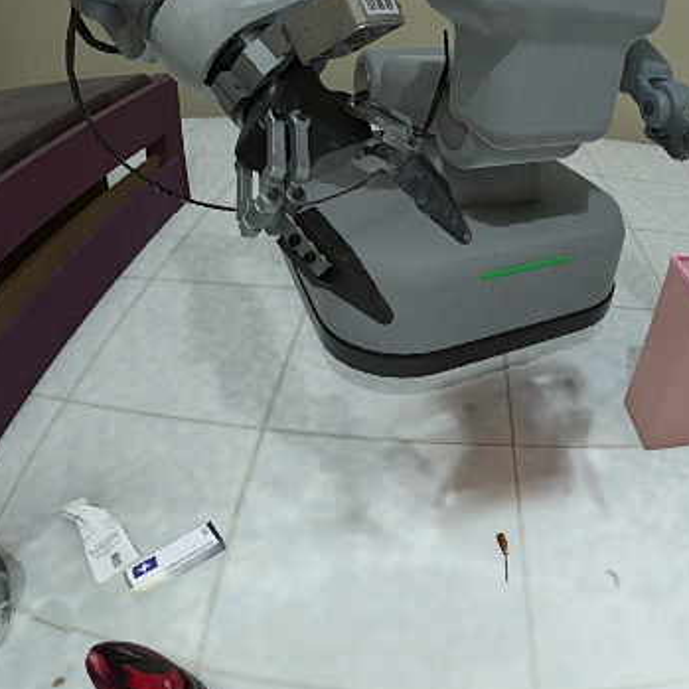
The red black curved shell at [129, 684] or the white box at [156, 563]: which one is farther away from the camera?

the white box

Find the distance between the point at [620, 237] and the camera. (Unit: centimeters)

about 85.1 cm

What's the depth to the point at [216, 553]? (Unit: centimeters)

about 70.4 cm

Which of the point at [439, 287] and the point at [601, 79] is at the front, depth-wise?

the point at [601, 79]

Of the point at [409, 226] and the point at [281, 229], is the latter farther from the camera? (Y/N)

N

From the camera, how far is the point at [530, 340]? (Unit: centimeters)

about 88.7 cm

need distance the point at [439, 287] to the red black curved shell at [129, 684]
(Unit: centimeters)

about 62.3 cm

